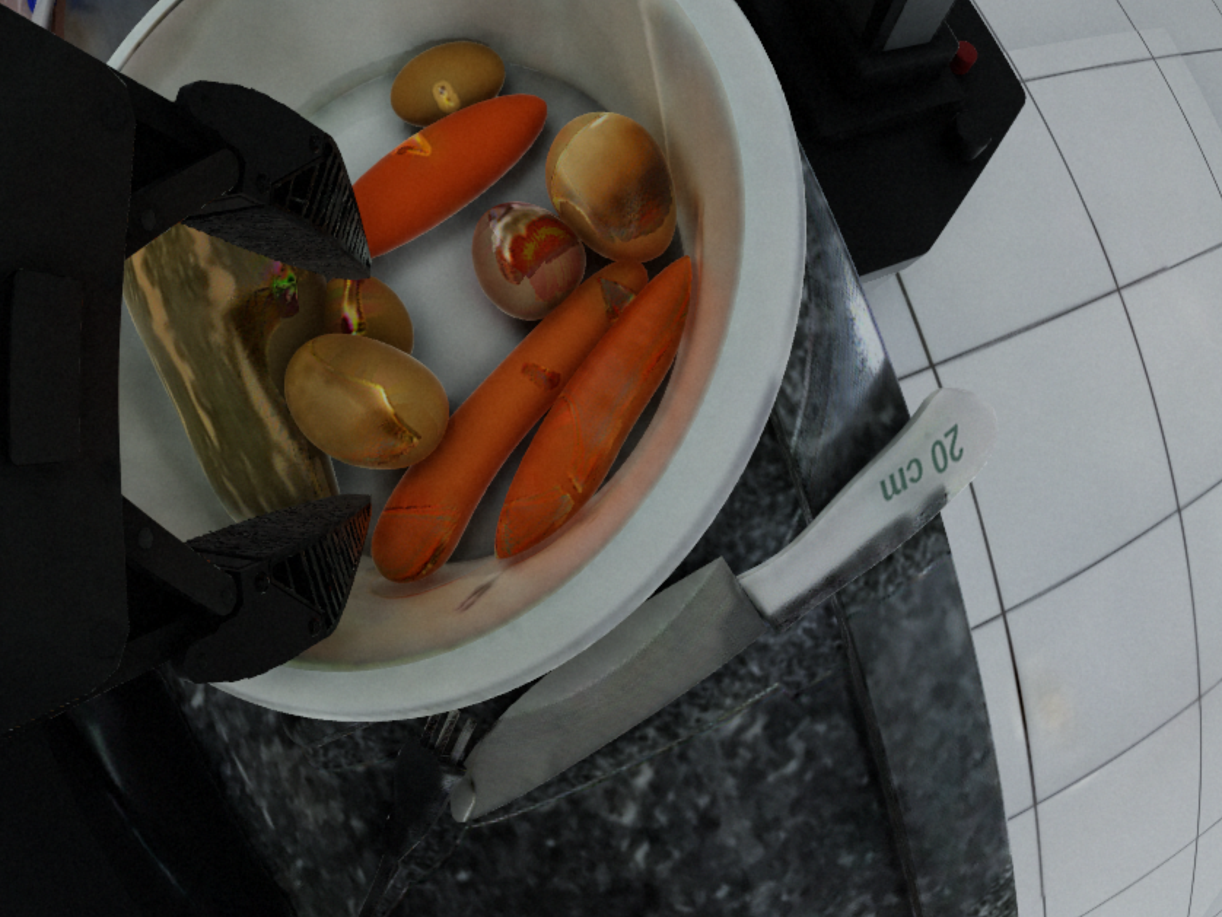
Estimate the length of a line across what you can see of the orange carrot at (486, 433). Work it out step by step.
Real size ~ 12.8 cm
Edges: (382, 577), (608, 265)
Size in the image = sqrt((608 - 382)**2 + (577 - 265)**2) = 385 px
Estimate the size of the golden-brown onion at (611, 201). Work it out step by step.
Real size ~ 4.9 cm
Edges: (611, 112), (611, 259)
Size in the image = 259 - 112 = 147 px
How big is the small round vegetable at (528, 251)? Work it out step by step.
Real size ~ 3.5 cm
Edges: (485, 295), (561, 220)
Size in the image = sqrt((561 - 485)**2 + (295 - 220)**2) = 107 px
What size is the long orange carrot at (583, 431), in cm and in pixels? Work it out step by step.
Real size ~ 11.1 cm
Edges: (510, 556), (688, 256)
Size in the image = sqrt((688 - 510)**2 + (556 - 256)**2) = 349 px
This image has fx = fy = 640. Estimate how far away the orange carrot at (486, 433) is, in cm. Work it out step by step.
Distance from the camera = focal length * real size / size in the image = 640 * 12.8 / 385 = 21.3 cm
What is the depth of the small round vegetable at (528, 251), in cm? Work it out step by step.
Distance from the camera = focal length * real size / size in the image = 640 * 3.5 / 107 = 20.9 cm
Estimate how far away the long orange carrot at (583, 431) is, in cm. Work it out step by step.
Distance from the camera = focal length * real size / size in the image = 640 * 11.1 / 349 = 20.4 cm
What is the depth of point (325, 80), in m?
0.235
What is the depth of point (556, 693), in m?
0.208
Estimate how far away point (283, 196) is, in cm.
12.5
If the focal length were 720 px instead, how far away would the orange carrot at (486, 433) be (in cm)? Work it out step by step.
Distance from the camera = focal length * real size / size in the image = 720 * 12.8 / 385 = 23.9 cm
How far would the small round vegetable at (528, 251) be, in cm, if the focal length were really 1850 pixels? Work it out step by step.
Distance from the camera = focal length * real size / size in the image = 1850 * 3.5 / 107 = 60.5 cm
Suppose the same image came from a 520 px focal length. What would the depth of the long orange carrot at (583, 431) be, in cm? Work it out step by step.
Distance from the camera = focal length * real size / size in the image = 520 * 11.1 / 349 = 16.5 cm
